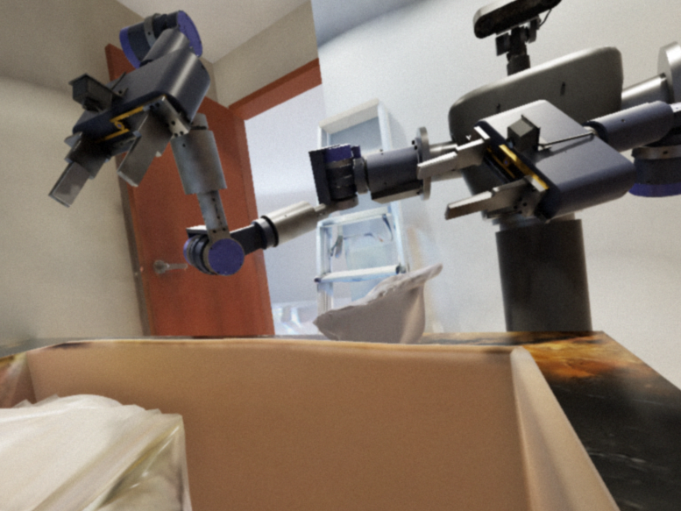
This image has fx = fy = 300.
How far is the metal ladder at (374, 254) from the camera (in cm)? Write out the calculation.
Real span ≈ 38.0 cm
Endpoints: (316, 266), (407, 248)
Span in pixels = √((407 − 316)² + (266 − 248)²) = 93 px
Depth = focal length × real span ÷ span in pixels = 300 × 38.0 ÷ 93 = 122.6 cm
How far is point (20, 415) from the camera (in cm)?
10.3
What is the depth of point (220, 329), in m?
1.591
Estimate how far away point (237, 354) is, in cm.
9.2
